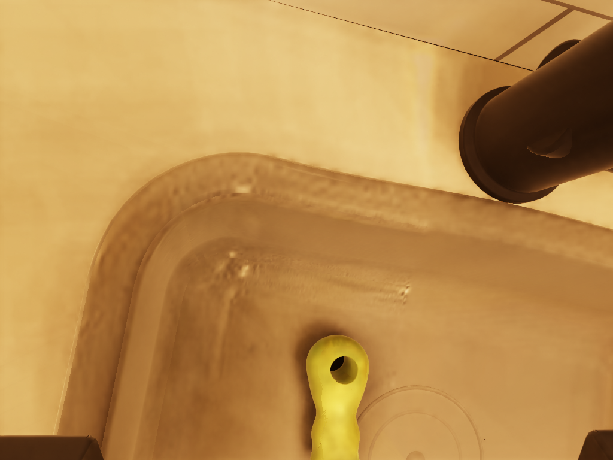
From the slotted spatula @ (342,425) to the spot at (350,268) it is 5.8 cm.
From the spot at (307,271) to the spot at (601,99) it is 12.7 cm.
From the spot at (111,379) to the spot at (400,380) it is 12.5 cm.
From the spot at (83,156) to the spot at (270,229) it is 6.2 cm.
